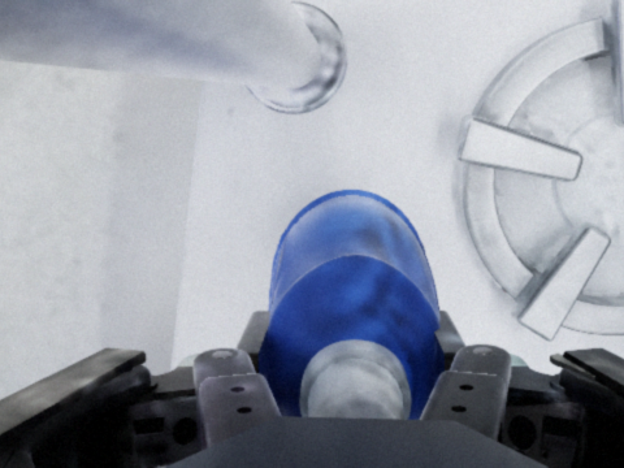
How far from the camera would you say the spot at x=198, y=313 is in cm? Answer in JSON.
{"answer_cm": 32.6}
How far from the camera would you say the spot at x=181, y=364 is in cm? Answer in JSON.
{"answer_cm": 16.7}
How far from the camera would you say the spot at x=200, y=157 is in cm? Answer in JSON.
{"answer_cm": 31.4}
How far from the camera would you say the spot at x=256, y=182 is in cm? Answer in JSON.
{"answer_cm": 31.5}
